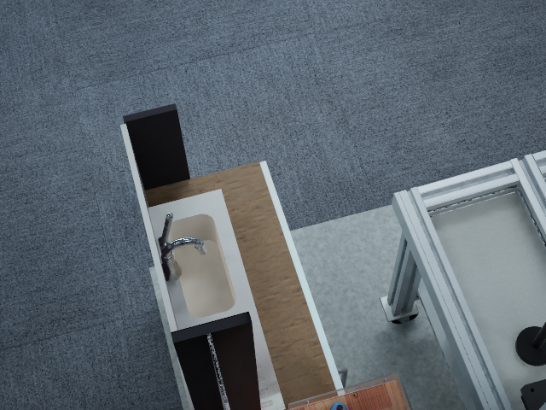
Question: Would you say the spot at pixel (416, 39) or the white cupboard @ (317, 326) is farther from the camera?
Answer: the spot at pixel (416, 39)

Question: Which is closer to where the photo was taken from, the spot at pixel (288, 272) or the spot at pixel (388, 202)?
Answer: the spot at pixel (288, 272)

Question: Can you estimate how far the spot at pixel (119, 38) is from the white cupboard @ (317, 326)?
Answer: 1.11 meters

